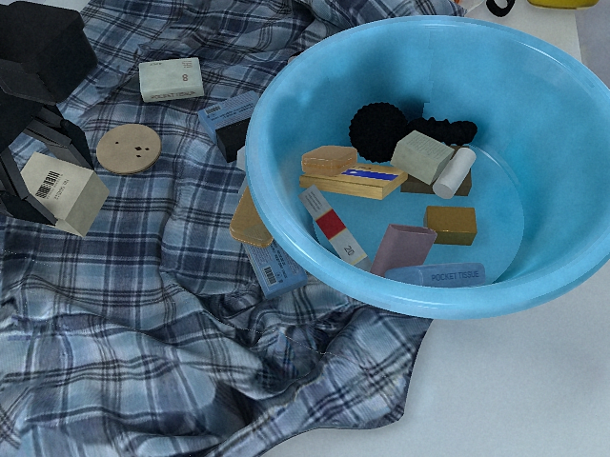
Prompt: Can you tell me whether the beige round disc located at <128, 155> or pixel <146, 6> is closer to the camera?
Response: beige round disc located at <128, 155>

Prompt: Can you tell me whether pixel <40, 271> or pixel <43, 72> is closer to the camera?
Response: pixel <43, 72>

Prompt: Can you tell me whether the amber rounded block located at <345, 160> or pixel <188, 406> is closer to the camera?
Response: pixel <188, 406>

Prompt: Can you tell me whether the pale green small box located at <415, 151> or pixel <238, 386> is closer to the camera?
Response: pixel <238, 386>

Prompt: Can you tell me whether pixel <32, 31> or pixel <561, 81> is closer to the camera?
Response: pixel <32, 31>

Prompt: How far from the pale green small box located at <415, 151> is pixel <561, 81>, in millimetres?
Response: 140

